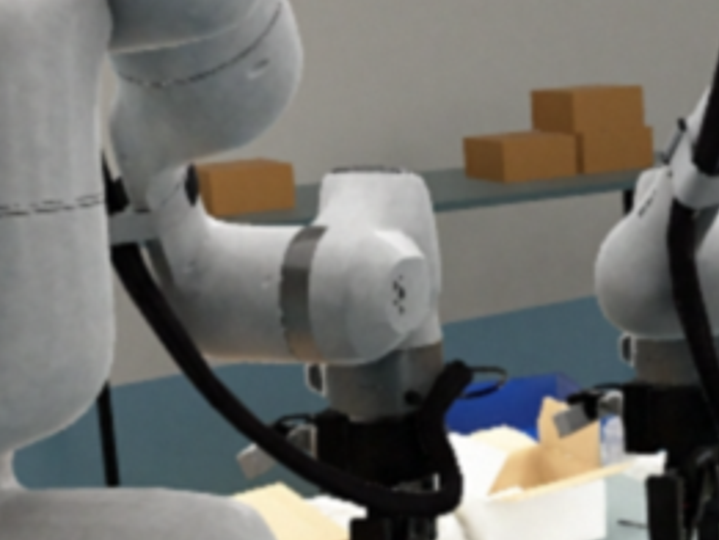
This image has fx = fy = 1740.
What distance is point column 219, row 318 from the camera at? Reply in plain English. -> Looks like 1199 millimeters.
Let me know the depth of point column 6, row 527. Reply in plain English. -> That's 818 millimeters.
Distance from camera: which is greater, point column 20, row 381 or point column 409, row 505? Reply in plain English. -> It would be point column 409, row 505.
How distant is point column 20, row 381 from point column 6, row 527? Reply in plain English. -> I get 76 millimeters.
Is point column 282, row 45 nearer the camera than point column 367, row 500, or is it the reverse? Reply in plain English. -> Pretty sure it's point column 282, row 45.
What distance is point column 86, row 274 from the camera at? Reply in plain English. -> About 809 millimeters from the camera.
